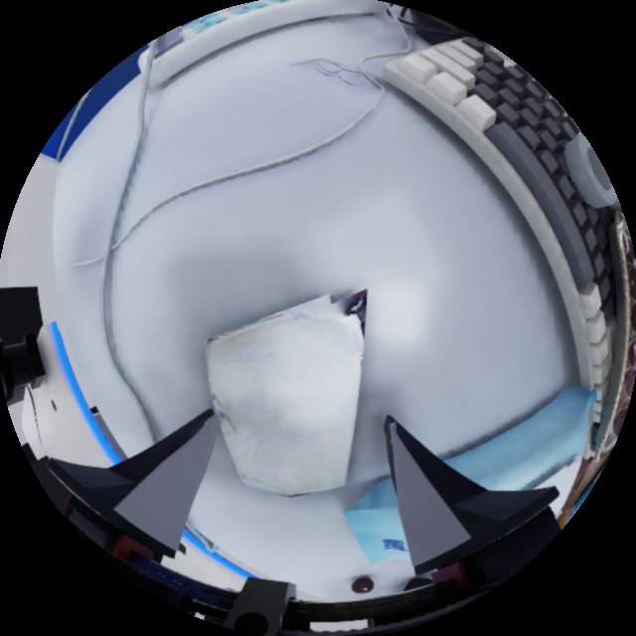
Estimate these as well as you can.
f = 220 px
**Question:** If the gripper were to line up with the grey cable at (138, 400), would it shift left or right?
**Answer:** My answer: left.

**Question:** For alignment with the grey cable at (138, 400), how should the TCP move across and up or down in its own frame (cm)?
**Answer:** You'd move 11.7 cm to the left and 1.3 cm down.

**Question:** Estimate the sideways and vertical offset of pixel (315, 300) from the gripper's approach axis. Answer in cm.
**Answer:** The sideways and vertical offset from the gripper's axis to pixel (315, 300) is 0.9 cm to the right and 5.7 cm up.

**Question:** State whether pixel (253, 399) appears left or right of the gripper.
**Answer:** Hmm, left.

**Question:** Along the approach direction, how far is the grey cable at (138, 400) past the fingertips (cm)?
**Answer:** It's 1.1 cm.

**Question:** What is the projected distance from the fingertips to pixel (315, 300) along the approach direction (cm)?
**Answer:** 1.3 cm.

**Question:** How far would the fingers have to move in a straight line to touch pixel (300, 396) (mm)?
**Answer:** Pixel (300, 396) is 15 mm away.

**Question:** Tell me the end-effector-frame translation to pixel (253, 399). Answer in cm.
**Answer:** The fingertips will meet pixel (253, 399) after a gripper-frame move of 2.1 cm to the left, 1.0 cm up and 0.5 cm forward.

